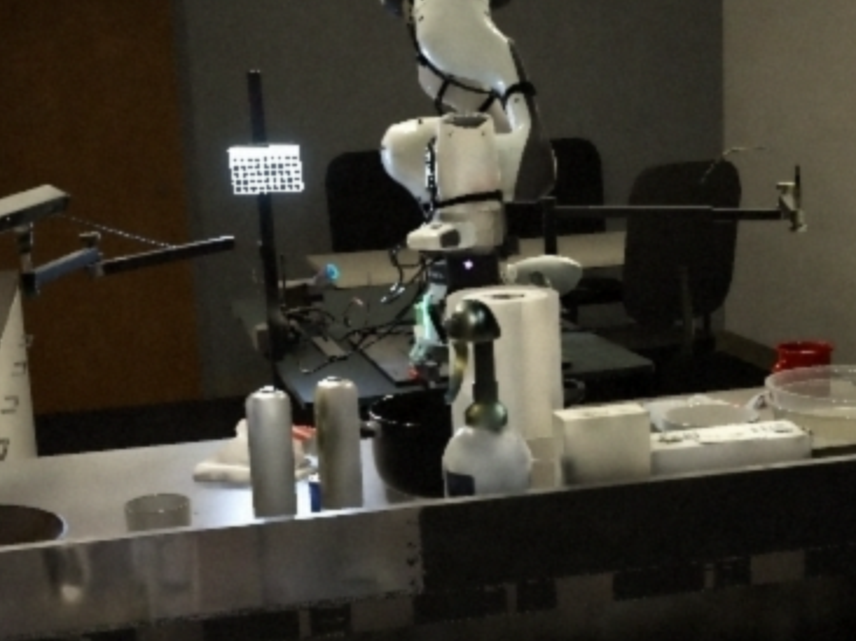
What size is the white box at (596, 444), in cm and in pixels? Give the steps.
Physical size ≈ 10.9 cm
Edge pixels: (552, 449), (650, 439)
Size in pixels = √((650 − 552)² + (449 − 439)²) = 99 px
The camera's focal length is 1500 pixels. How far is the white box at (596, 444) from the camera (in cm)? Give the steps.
Depth = focal length × physical size ÷ size in pixels = 1500 × 10.9 ÷ 99 = 165.2 cm
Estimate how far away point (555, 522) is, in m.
1.646
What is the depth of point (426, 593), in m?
1.635
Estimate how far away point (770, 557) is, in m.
1.792
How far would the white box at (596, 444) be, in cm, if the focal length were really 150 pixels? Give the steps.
Depth = focal length × physical size ÷ size in pixels = 150 × 10.9 ÷ 99 = 16.5 cm
